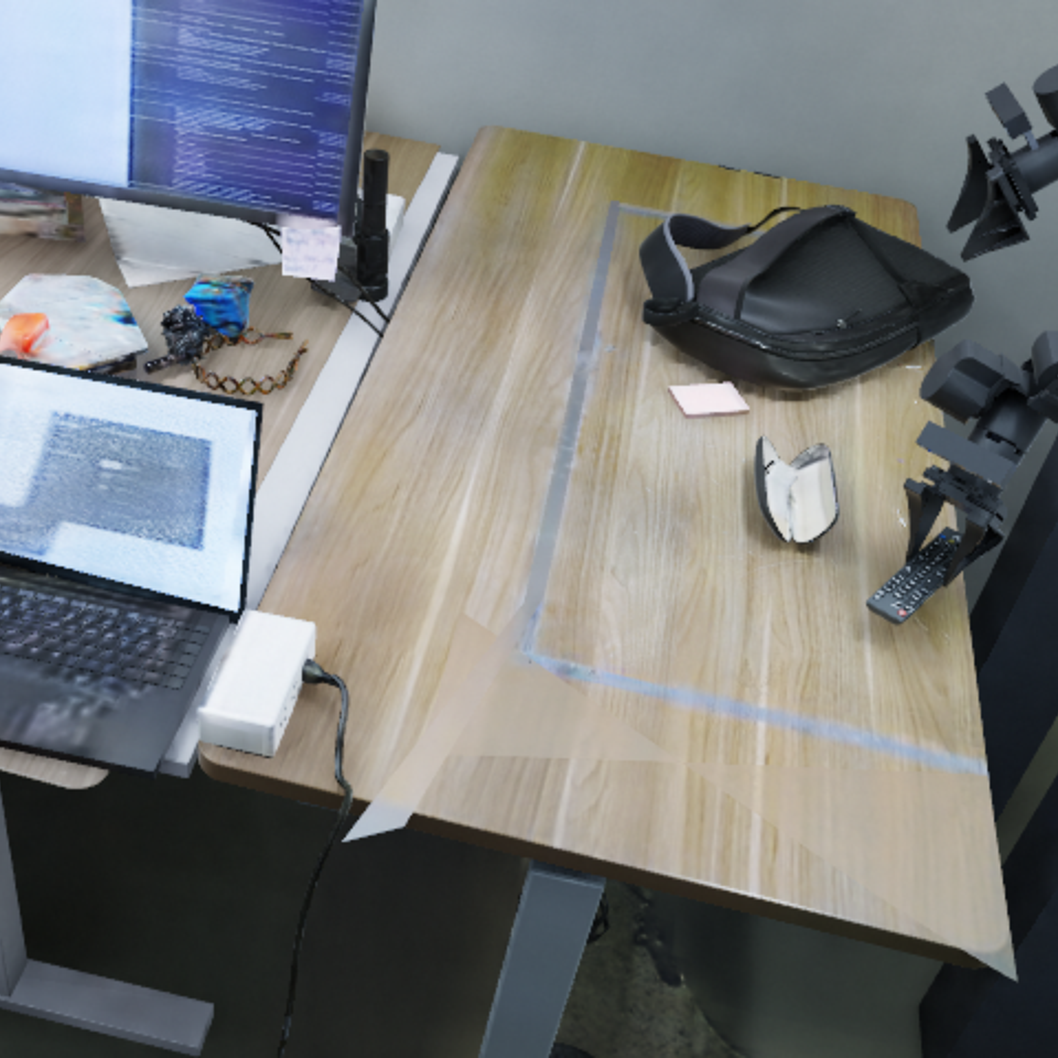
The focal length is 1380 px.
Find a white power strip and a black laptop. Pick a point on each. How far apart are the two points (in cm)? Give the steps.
White power strip: pixel (272, 668), depth ≈ 127.6 cm
Black laptop: pixel (117, 483), depth ≈ 144.7 cm
Offset across the image ≈ 25.3 cm
Depth offset = 144.7 − 127.6 = 17.1 cm
Straight-line distance = √(offset across the image² + depth offset²) = √(25.3² + 17.1²) = 30.5 cm
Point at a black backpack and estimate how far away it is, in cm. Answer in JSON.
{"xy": [869, 283], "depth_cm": 193.4}
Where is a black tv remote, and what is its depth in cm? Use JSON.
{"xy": [898, 605], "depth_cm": 142.3}
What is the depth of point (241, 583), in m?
1.45
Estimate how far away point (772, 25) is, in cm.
218.0
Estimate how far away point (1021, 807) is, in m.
2.45
